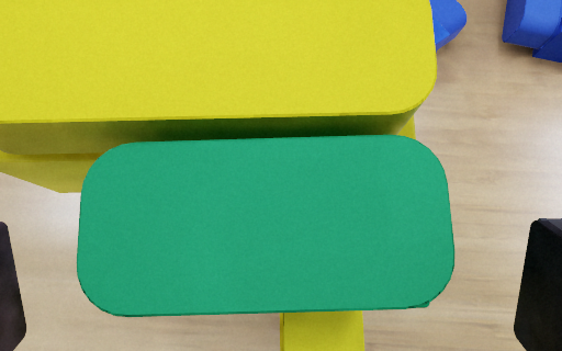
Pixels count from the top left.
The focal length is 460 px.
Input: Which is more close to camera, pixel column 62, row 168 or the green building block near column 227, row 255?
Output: green building block near column 227, row 255
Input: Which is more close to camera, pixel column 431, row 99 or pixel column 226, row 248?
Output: pixel column 226, row 248
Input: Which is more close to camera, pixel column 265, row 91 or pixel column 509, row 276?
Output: pixel column 265, row 91
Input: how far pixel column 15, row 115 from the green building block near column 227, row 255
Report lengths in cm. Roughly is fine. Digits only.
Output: 4
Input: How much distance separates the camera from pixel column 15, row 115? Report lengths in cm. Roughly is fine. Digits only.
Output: 8
